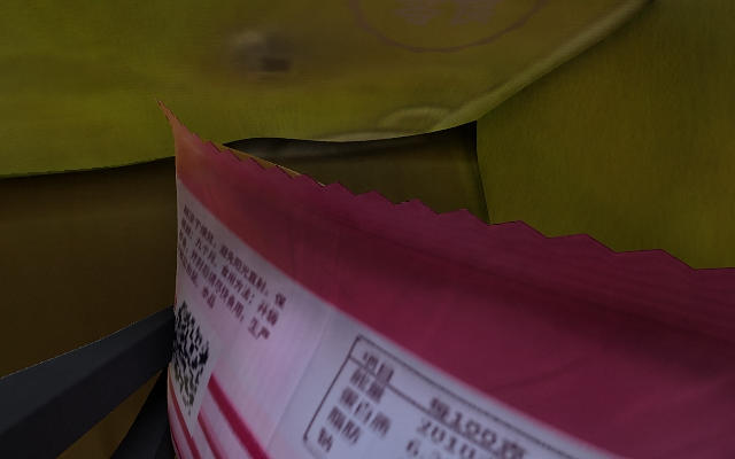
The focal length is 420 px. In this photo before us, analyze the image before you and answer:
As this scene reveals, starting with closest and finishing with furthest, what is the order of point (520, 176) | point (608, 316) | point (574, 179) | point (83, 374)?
1. point (608, 316)
2. point (83, 374)
3. point (574, 179)
4. point (520, 176)

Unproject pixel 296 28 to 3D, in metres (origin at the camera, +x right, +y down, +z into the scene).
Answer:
(-0.014, -0.039, 0.081)

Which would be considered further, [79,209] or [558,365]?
[79,209]

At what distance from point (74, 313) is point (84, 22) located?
0.120m

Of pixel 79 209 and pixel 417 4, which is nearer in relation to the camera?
pixel 417 4

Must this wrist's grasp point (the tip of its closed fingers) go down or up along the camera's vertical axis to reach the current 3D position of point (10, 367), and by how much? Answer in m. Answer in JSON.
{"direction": "down", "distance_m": 0.027}

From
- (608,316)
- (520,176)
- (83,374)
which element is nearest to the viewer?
(608,316)

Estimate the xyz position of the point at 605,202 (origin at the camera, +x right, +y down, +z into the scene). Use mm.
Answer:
(58, -7, 102)

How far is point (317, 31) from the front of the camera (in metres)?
0.083

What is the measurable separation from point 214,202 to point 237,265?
14 mm

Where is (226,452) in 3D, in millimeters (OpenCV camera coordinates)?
(-23, 37, 69)

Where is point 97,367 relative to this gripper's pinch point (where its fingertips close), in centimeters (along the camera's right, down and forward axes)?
(-4.2, -0.3, -4.4)

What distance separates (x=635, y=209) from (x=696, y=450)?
0.066 m

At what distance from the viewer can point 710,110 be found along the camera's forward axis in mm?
75

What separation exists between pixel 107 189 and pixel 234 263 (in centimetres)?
10.5

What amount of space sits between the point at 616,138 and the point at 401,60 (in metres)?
0.052

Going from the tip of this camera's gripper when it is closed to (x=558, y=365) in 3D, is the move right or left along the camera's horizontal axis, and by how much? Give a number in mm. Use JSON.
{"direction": "right", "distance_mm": 21}

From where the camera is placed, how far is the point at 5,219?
0.154m

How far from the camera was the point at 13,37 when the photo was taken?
73mm

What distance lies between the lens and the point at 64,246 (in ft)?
0.506

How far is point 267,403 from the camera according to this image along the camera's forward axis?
0.065 m

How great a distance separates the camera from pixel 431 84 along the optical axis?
0.117 meters

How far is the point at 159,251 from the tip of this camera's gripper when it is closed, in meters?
0.088

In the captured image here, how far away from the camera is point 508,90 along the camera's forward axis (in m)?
0.118

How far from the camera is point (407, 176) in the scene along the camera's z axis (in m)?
0.154

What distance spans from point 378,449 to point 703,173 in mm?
77

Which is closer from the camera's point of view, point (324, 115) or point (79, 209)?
point (324, 115)
